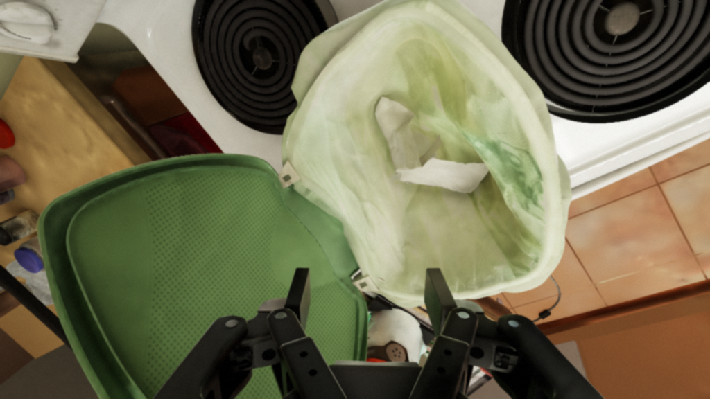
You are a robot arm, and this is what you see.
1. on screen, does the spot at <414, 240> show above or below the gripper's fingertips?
above
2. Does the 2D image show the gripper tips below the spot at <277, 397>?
no
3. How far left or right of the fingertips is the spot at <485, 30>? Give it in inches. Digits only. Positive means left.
-3.7
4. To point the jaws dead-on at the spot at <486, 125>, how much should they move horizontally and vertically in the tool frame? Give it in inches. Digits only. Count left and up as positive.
(-4.4, 2.9)
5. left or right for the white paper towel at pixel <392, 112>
right
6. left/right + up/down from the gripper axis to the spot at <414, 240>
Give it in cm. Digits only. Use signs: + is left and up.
(-6.1, -6.0)
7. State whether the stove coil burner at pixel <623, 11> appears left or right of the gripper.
right
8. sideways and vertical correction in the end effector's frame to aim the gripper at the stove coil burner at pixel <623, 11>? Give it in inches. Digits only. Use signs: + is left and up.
(-11.1, 7.3)
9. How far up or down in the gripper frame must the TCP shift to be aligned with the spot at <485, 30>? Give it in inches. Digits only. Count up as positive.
5.9
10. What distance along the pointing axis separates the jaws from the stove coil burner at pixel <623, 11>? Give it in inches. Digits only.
9.6
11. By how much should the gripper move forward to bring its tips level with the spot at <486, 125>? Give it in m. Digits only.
0.145
